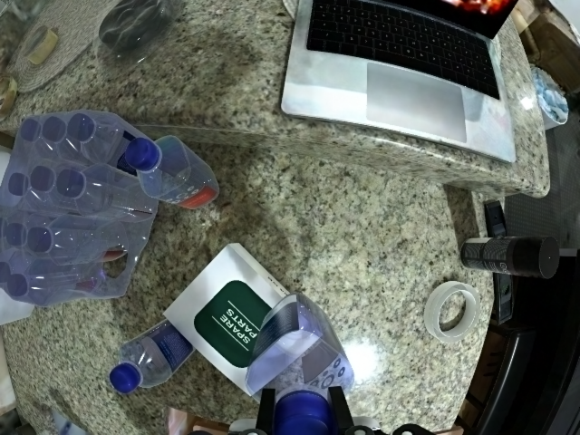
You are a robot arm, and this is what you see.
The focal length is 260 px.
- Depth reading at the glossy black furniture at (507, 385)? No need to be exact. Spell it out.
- Twenty-eight inches.
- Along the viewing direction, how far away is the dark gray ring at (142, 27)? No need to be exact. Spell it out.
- Ten inches.
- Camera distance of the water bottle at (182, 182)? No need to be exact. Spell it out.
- Ten inches.
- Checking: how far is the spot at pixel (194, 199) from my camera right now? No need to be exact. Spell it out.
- Thirteen inches.
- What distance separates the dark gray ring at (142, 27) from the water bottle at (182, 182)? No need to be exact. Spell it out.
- Nine inches.
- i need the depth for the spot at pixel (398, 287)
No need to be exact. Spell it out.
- Fifteen inches.
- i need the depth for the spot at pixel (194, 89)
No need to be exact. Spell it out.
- Eleven inches.
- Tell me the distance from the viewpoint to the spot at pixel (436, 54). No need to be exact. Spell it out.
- Ten inches.
